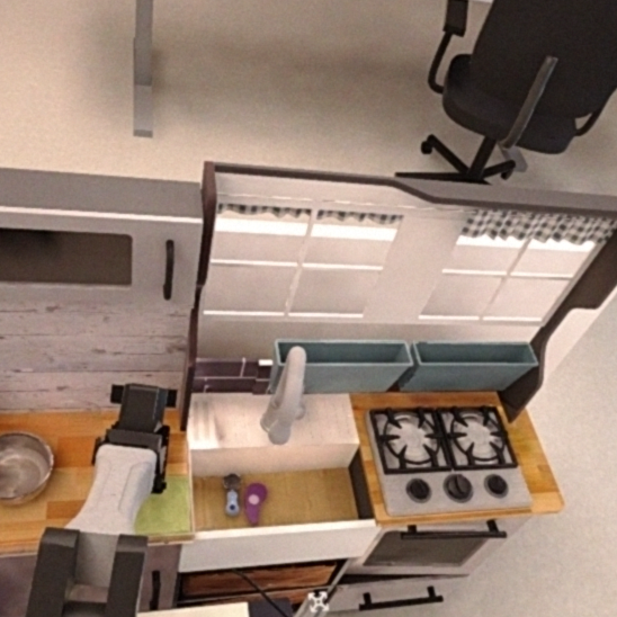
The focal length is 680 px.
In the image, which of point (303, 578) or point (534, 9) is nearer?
point (303, 578)

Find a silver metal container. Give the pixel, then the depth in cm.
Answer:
[14, 457], 110.7 cm

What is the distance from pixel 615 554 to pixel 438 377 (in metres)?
0.991

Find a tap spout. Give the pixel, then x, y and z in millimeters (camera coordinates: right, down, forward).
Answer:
(287, 392), at (-31, 127, 1016)

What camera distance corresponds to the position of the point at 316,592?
1.520 meters

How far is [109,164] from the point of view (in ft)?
8.051

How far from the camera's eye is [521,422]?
137.7cm

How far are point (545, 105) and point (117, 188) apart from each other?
173.6cm

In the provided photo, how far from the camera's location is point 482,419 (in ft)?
4.417

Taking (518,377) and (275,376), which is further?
(518,377)

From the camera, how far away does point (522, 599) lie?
1.678 metres

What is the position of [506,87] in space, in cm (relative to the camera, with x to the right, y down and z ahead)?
(62.7, -69.9, 216.7)

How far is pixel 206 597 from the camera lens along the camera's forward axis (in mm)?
1352

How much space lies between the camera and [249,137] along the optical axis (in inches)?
107.90

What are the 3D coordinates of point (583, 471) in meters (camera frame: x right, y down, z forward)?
(0.830, 0.490, 1.989)

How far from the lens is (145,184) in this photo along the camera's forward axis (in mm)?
870

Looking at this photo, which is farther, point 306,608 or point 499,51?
point 499,51

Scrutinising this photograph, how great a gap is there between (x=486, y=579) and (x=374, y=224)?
52.76 inches

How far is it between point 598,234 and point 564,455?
1.140 metres
